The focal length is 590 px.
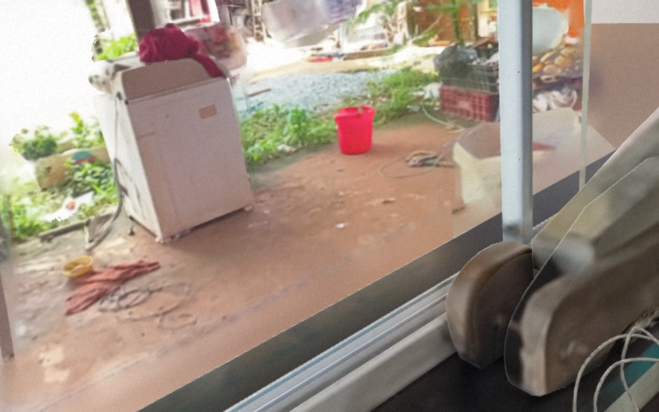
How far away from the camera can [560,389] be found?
0.30 metres

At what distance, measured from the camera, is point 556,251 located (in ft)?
0.94

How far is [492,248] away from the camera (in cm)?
31.9

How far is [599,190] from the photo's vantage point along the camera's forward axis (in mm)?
315

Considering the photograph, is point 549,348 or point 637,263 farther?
point 637,263

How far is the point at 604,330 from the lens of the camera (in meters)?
0.30

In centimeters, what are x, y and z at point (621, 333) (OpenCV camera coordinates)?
(15.5, 6.8, 31.4)

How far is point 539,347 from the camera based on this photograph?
272 millimetres

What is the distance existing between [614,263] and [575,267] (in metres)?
0.03

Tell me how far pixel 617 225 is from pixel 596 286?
3.1 centimetres

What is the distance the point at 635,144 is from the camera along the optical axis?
0.33 m

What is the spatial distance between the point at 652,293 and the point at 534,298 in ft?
0.31

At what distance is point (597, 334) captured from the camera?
0.30 m

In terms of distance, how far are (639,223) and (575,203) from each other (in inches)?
1.25

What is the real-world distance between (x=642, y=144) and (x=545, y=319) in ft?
0.42

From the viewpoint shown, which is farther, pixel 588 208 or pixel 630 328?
pixel 630 328

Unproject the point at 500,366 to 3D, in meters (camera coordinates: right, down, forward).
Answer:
(0.093, 0.087, 0.321)

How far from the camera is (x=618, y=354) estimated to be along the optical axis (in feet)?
1.04

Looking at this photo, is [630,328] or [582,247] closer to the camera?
[582,247]

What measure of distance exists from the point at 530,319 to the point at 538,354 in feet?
0.05

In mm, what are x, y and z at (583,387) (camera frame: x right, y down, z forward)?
(129, 92, 299)
